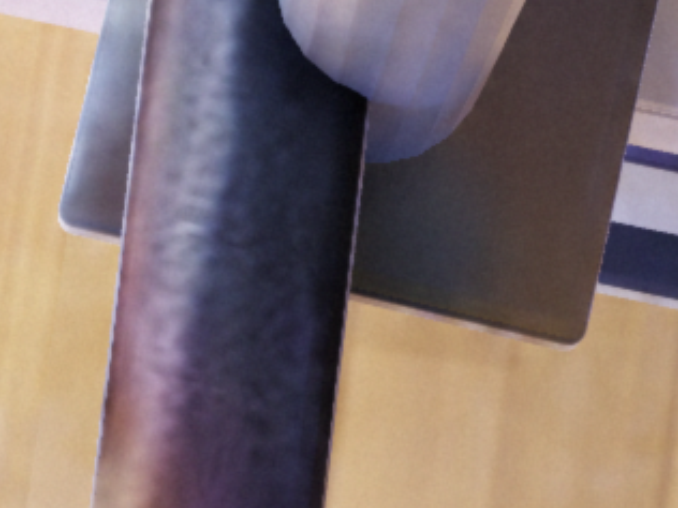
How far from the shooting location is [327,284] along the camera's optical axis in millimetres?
640

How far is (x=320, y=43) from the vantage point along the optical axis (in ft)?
2.053

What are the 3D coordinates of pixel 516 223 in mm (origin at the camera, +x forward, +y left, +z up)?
(703, -29, 5)

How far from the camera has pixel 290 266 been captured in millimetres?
640

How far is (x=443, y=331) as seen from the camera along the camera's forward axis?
4.727 ft

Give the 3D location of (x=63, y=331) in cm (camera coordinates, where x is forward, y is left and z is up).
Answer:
(143.5, 9.2, -2.6)

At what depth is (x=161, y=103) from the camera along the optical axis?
0.641 metres

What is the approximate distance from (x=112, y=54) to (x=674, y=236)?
0.378 metres

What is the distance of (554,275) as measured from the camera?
0.702 m

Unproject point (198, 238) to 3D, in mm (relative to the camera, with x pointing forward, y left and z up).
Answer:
(639, 21, 2)

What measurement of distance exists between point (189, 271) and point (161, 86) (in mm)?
28

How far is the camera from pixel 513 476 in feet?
4.708

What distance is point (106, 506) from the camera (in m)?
0.635

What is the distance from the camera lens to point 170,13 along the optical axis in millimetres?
643
